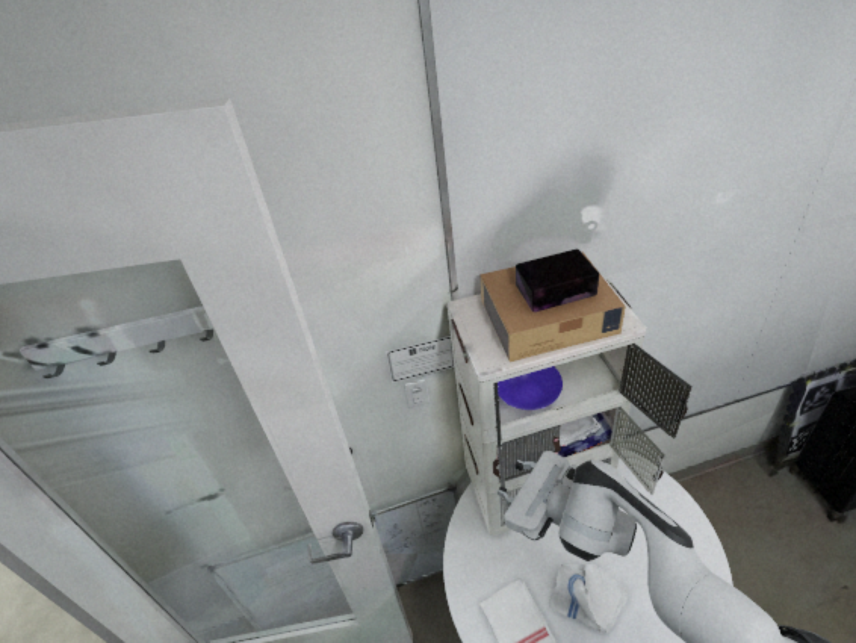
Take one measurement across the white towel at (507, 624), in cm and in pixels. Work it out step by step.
True size ≈ 15.7 cm
Edge pixels: (491, 633), (538, 609)
Size in the image = √((538 - 491)² + (633 - 609)²) = 53 px
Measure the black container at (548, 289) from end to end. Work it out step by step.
True size ≈ 19.9 cm
Edge pixels: (518, 289), (595, 270)
Size in the image = √((595 - 518)² + (289 - 270)²) = 79 px
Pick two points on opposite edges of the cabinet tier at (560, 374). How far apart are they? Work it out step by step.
True size ≈ 50.1 cm
Edge pixels: (467, 401), (645, 351)
Size in the image = √((645 - 467)² + (401 - 351)²) = 185 px
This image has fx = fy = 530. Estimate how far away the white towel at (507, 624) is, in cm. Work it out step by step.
Depth = focal length × true size / size in the image = 530 × 15.7 / 53 = 157.0 cm
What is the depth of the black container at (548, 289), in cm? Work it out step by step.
Depth = focal length × true size / size in the image = 530 × 19.9 / 79 = 133.5 cm
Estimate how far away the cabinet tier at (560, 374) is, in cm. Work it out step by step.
Depth = focal length × true size / size in the image = 530 × 50.1 / 185 = 143.5 cm
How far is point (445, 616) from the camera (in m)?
2.289
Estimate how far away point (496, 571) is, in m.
1.718
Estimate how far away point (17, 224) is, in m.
0.877
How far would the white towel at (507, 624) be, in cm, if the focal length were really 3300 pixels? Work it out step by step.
Depth = focal length × true size / size in the image = 3300 × 15.7 / 53 = 977.5 cm
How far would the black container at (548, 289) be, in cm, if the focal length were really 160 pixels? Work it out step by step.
Depth = focal length × true size / size in the image = 160 × 19.9 / 79 = 40.3 cm
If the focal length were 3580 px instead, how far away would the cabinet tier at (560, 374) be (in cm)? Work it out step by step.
Depth = focal length × true size / size in the image = 3580 × 50.1 / 185 = 969.5 cm
